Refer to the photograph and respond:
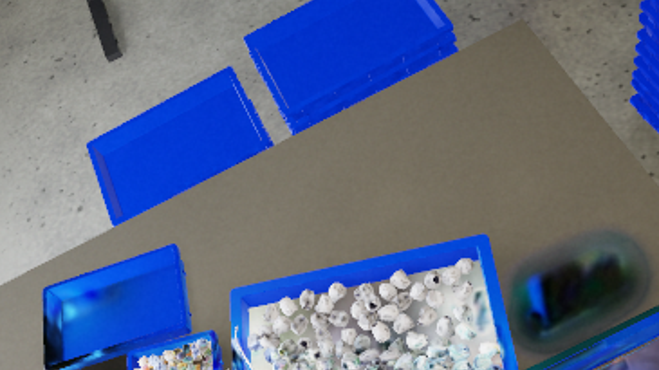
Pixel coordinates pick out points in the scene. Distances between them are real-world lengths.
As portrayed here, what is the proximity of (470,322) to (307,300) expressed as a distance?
1.149 ft

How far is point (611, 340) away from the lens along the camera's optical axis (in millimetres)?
1417

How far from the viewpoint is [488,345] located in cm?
146.6

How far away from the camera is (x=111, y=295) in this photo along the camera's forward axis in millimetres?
1855

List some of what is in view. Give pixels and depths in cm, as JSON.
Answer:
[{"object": "grey white hollow lumps", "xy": [414, 358], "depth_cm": 150.5}]

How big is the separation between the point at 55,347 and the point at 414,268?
864 mm

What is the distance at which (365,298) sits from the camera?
5.206ft

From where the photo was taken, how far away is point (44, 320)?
5.880ft

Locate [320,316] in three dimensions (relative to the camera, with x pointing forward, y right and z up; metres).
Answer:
(1.614, -0.019, -0.281)

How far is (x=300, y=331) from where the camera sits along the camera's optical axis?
1.613m

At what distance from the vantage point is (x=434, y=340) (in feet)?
4.967

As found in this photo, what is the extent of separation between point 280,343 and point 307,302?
0.107 metres

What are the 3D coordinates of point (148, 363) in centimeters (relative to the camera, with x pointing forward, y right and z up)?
(166.5, -39.8, -39.5)

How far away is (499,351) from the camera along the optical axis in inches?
57.42
